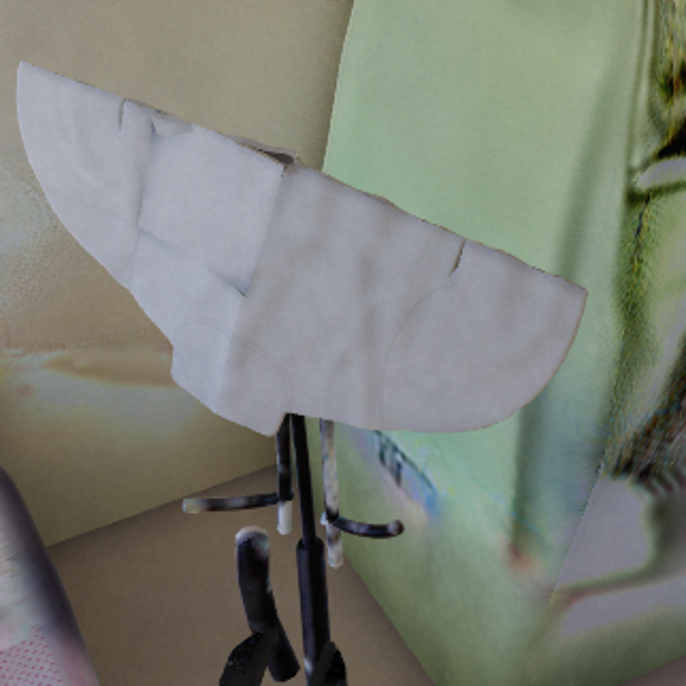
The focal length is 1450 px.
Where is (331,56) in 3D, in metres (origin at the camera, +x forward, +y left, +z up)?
(3.120, 0.026, 0.625)

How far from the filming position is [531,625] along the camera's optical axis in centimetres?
285.4

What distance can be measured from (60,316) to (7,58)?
2.043 ft

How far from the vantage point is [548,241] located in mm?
2516

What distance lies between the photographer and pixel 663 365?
8.419 ft

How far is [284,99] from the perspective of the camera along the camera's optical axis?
3126 mm

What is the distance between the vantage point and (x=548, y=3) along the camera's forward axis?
2414mm

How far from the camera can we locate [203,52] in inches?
117.06

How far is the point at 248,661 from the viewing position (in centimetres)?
165.1

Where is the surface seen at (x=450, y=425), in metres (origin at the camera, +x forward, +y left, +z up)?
(1.412, -0.105, -0.078)

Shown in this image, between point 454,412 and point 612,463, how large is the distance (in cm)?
129.2

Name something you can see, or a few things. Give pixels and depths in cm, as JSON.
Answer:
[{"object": "black metal coat rack", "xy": [309, 612], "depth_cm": 173.8}, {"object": "white cloth", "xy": [280, 312], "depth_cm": 143.6}]

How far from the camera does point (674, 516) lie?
112.93 inches
